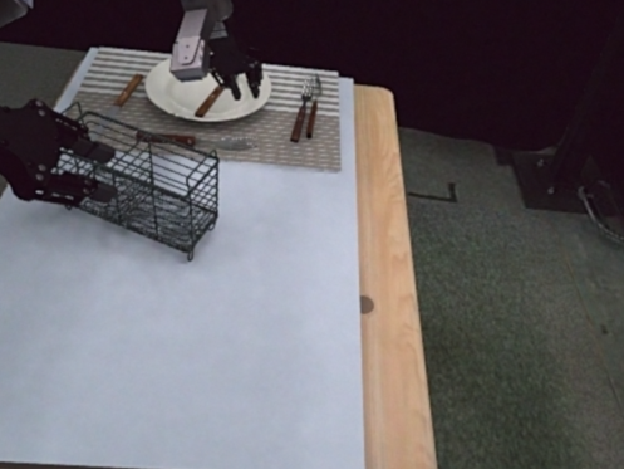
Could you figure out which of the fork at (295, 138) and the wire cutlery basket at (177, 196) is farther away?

The fork

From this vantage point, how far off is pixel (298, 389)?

70.7 centimetres

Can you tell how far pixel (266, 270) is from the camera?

82.6 centimetres

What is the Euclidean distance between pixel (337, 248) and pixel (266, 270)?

10.9 centimetres

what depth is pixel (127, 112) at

103.7 centimetres

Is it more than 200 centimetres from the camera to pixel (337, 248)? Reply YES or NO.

NO

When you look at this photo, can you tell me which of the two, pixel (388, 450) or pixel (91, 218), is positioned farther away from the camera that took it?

Pixel (91, 218)

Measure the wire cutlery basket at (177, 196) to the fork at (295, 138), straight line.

33.6 centimetres

